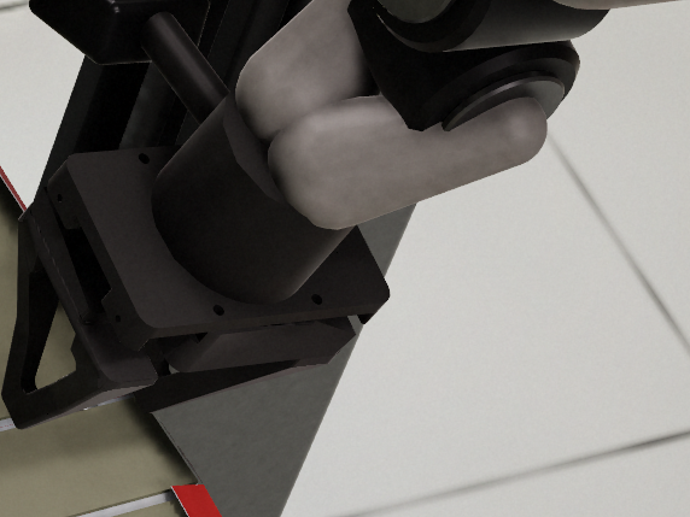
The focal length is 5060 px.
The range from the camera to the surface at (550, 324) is 2.92 metres.
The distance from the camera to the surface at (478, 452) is 2.84 metres.
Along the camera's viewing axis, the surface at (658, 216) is 3.00 metres out.
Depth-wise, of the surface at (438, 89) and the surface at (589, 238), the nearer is the surface at (438, 89).
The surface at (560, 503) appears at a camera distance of 2.83 metres.
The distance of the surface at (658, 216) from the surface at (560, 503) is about 0.25 metres.
